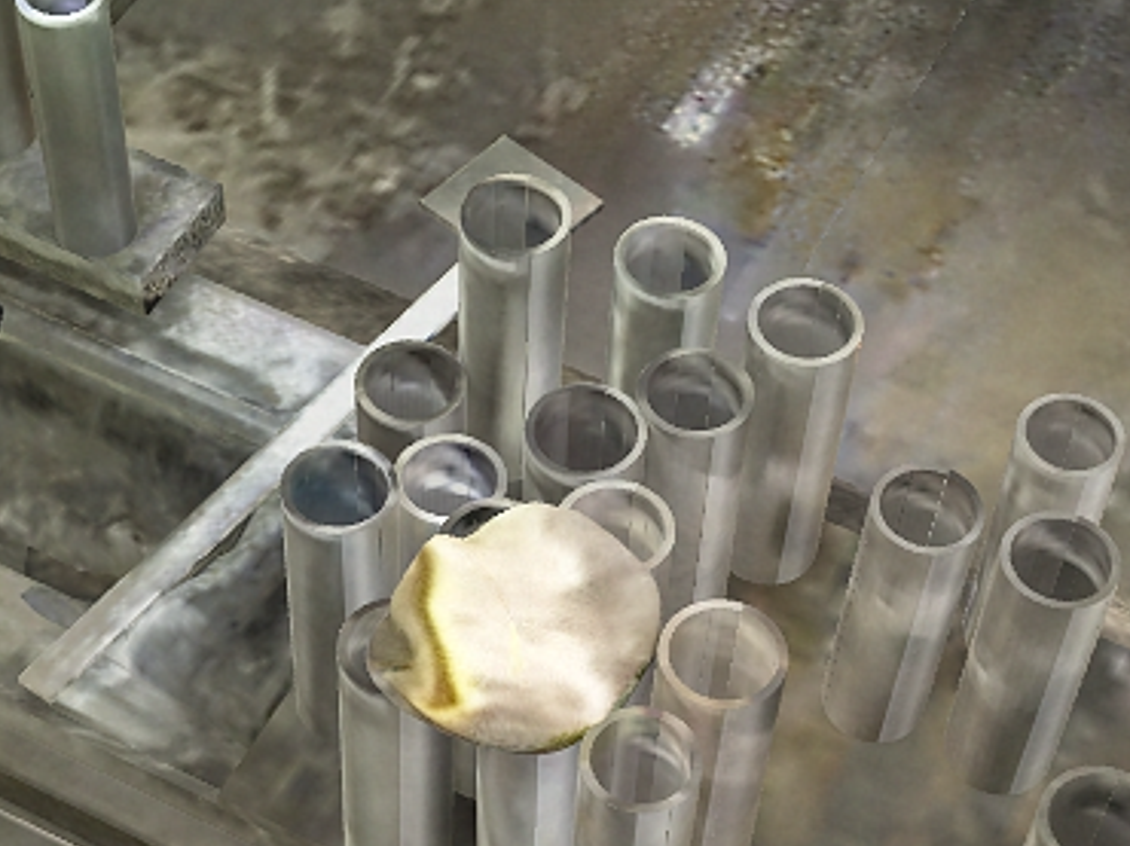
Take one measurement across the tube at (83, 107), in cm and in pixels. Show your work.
Real size ~ 4.3 cm
Opposite edges: (36, 116), (122, 101)
Size in pixels = sqrt((122 - 36)**2 + (116 - 101)**2) = 87 px
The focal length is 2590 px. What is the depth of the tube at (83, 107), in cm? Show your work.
Depth = focal length * real size / size in pixels = 2590 * 4.3 / 87 = 128.0 cm
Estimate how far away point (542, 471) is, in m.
1.120
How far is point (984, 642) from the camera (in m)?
1.145
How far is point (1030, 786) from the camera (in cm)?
121.9
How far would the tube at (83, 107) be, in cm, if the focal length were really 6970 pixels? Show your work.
Depth = focal length * real size / size in pixels = 6970 * 4.3 / 87 = 344.5 cm
